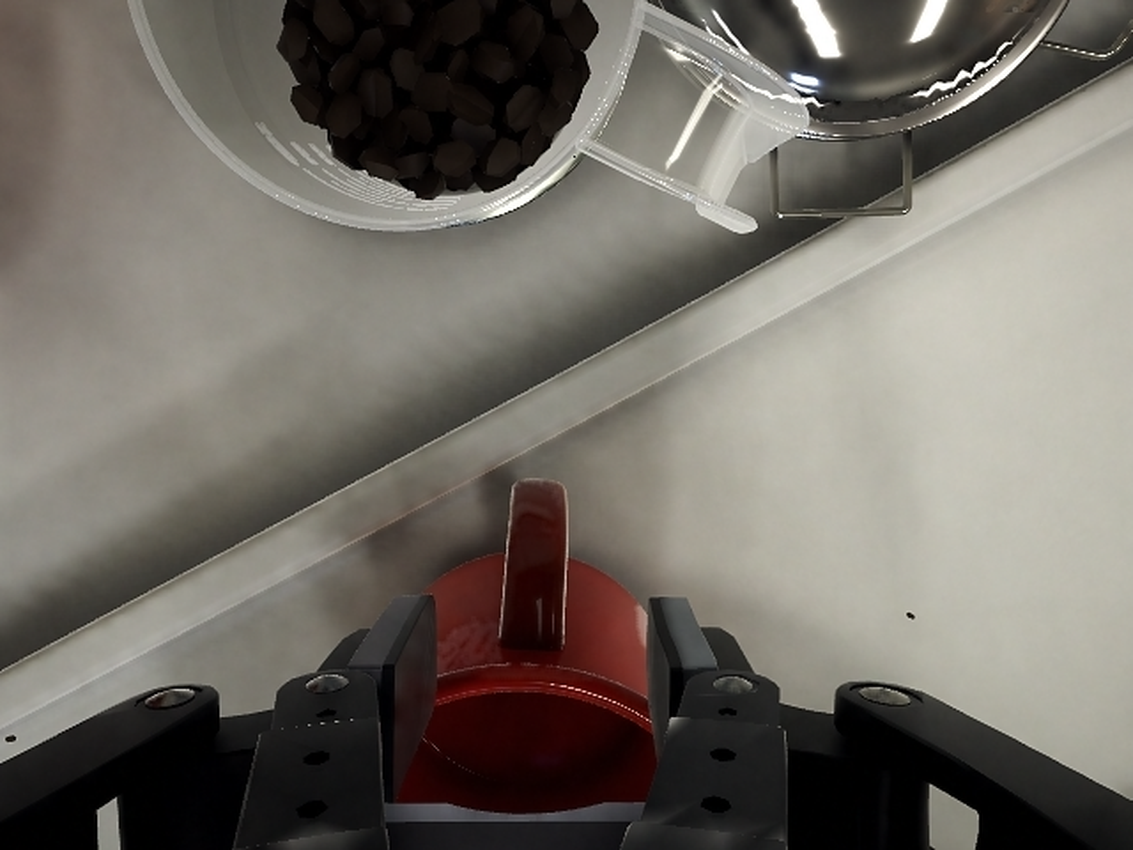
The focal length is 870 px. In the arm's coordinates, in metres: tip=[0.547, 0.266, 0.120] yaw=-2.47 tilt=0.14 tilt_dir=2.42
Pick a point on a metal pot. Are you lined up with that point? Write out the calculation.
Metal pot: at (1013, 57)
Where the gripper would land: (541, 584)
Error right in the picture ≈ 0.101 m
Error up in the picture ≈ 0.109 m
Picture right, in the arm's axes = (cos(yaw), sin(yaw)) = (cos(-2.47), sin(-2.47)) = (-0.783, -0.622)
Picture up, in the arm's axes = (-sin(yaw), cos(yaw)) = (0.622, -0.783)
Move = error right × picture right + error up × picture up = 0.101 × (-0.783, -0.622) + 0.109 × (0.622, -0.783) = (-0.011, -0.148) m
New position = tip + move = (0.547, 0.266) + (-0.011, -0.148) = (0.536, 0.118) m
Length of the move = √((-0.011)² + (-0.148)²) = 0.148 m
Lined up (within 0.02 m)? 0.148 ≥ 0.02, so no
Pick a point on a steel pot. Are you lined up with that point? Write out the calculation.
Steel pot: at (781, 213)
Where the gripper would land: (541, 584)
Error right in the picture ≈ 0.055 m
Error up in the picture ≈ 0.077 m
Picture right, in the arm's axes = (cos(yaw), sin(yaw)) = (cos(-2.47), sin(-2.47)) = (-0.783, -0.622)
Picture up, in the arm's axes = (-sin(yaw), cos(yaw)) = (0.622, -0.783)
Move = error right × picture right + error up × picture up = 0.055 × (-0.783, -0.622) + 0.077 × (0.622, -0.783) = (0.005, -0.095) m
New position = tip + move = (0.547, 0.266) + (0.005, -0.095) = (0.552, 0.171) m
Length of the move = √(0.005² + (-0.095)²) = 0.095 m
Lined up (within 0.02 m)? 0.095 ≥ 0.02, so no
